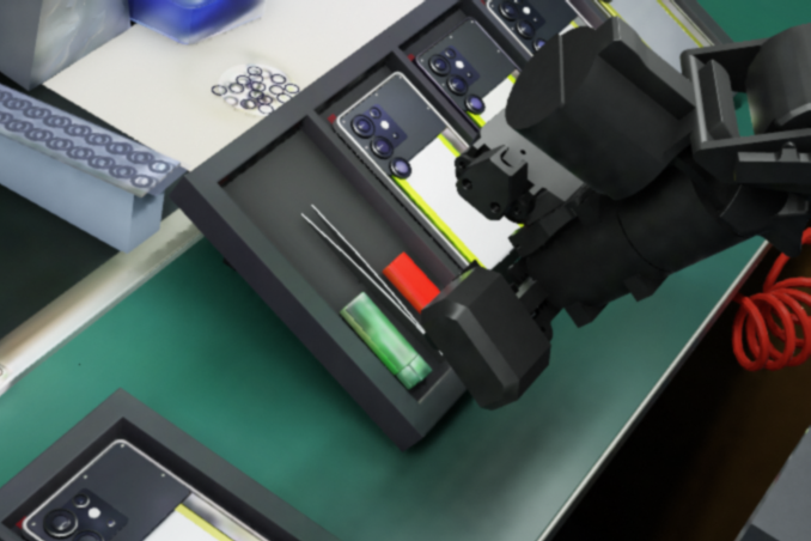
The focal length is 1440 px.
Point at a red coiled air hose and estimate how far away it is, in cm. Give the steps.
Pixel: (766, 350)
Edges: (736, 312), (805, 312)
Size in pixels = 805 - 736 = 69 px
Physical size ≈ 5.5 cm
Distance from the camera = focal length * physical size / size in pixels = 1440 * 5.5 / 69 = 114.8 cm
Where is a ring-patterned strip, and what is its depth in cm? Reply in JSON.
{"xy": [66, 138], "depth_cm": 91.2}
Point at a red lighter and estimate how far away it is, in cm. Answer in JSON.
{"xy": [422, 290], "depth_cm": 89.5}
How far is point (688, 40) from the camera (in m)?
1.153
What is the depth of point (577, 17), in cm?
109.8
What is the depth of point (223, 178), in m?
0.855
